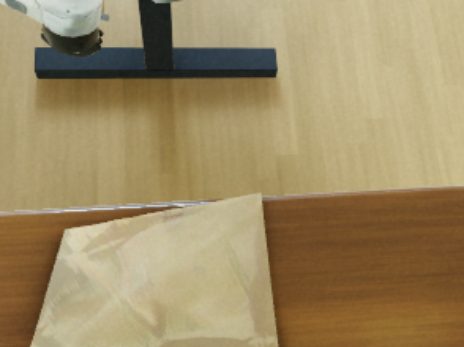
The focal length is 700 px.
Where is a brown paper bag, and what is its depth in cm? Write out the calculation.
Pixel: (130, 297)
Edge pixels: (35, 332), (272, 302)
Size in the image = √((272 - 35)² + (332 - 302)²) = 239 px
Physical size ≈ 17.6 cm
Depth = focal length · physical size / size in the image = 700 · 17.6 / 239 = 51.5 cm
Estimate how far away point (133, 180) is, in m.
1.697
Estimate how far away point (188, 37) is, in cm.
187.1
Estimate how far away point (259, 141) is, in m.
1.793
